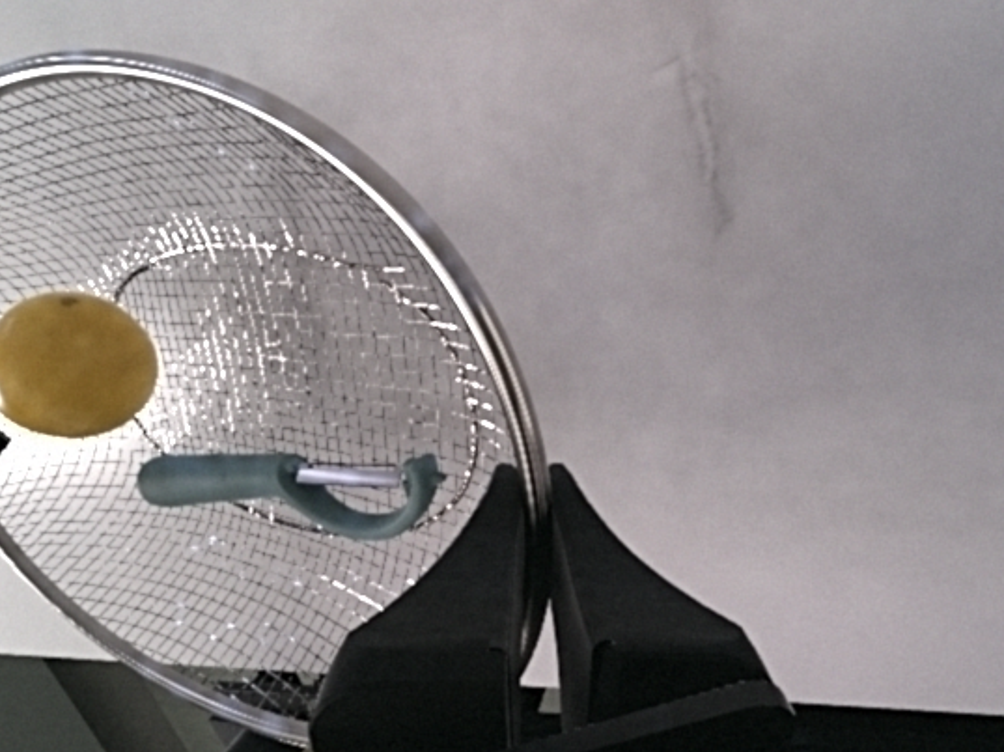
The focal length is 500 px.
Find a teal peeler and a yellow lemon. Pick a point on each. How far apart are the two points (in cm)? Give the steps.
Teal peeler: at (211, 486), depth ≈ 20.6 cm
Yellow lemon: at (92, 368), depth ≈ 19.3 cm
Difference across the image ≈ 6.3 cm
Depth difference = 20.6 − 19.3 = 1.3 cm
Distance = √(difference across the image² + depth difference²) = √(6.3² + 1.3²) = 6.4 cm
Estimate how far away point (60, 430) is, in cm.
20.1
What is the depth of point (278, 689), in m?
0.351
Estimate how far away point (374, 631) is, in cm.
6.2
